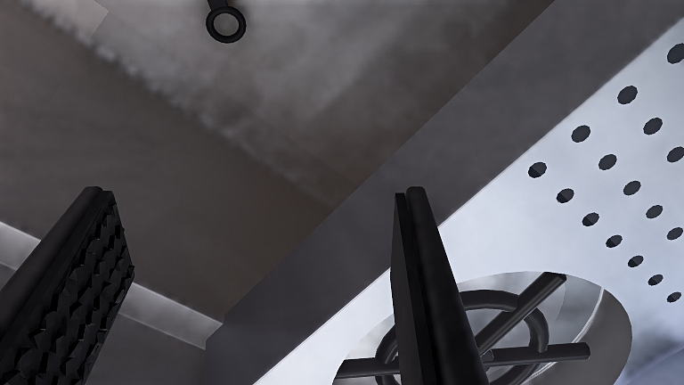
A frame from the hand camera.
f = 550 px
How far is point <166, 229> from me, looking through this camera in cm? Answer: 24.9
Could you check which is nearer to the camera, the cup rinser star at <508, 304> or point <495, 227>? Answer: point <495, 227>
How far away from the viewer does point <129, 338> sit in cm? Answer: 21.8
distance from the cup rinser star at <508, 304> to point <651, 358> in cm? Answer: 6.6
